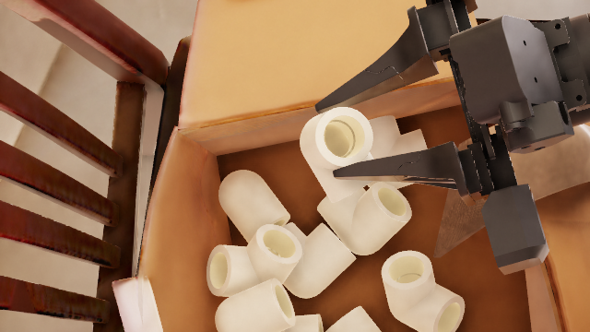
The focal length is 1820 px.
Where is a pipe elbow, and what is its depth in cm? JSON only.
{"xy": [430, 298], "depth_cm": 117.5}
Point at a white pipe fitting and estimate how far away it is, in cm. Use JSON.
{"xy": [336, 145], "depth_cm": 103.6}
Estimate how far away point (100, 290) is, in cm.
150.8
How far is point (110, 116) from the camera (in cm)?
196.9
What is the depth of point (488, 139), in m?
0.972
